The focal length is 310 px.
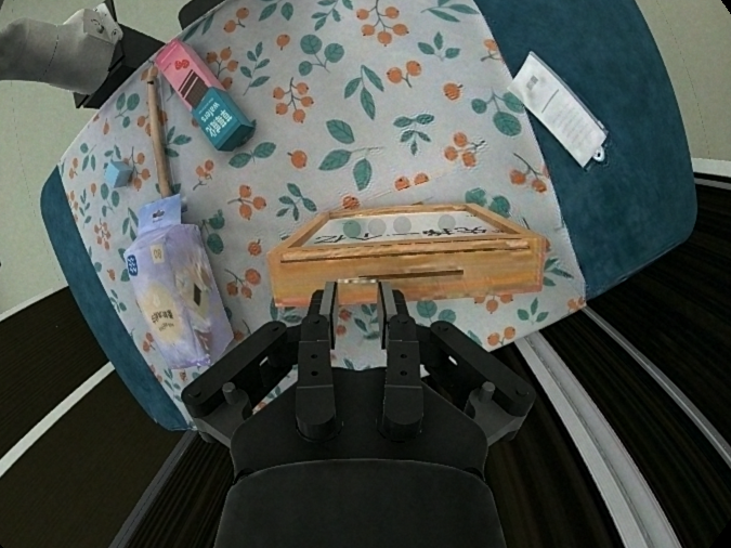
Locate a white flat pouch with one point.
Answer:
(548, 99)

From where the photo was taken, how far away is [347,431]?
0.289 feet

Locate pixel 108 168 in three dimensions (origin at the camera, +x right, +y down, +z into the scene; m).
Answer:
(-0.449, -0.183, 0.392)

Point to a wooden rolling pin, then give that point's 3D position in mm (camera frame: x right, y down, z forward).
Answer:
(155, 115), at (-342, -258, 380)

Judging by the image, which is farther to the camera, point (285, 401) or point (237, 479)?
point (285, 401)

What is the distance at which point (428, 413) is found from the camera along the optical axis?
0.095 meters

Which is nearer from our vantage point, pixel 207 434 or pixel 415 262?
pixel 207 434

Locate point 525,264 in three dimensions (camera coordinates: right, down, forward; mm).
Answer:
(124, -7, 220)

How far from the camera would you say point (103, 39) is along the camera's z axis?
305 millimetres

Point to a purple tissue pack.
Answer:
(191, 321)

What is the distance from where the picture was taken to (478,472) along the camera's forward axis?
0.246ft

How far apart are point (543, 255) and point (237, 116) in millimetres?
398

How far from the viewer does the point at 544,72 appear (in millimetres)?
338

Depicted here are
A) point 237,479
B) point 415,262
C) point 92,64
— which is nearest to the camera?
point 237,479

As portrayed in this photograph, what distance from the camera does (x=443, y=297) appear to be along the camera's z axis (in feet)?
0.765

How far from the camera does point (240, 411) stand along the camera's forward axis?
9.9 cm

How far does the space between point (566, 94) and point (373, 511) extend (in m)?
0.526

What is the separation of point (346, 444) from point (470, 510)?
4.5 centimetres

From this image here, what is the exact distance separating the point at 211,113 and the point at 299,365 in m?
0.401

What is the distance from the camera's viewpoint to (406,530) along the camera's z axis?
41mm
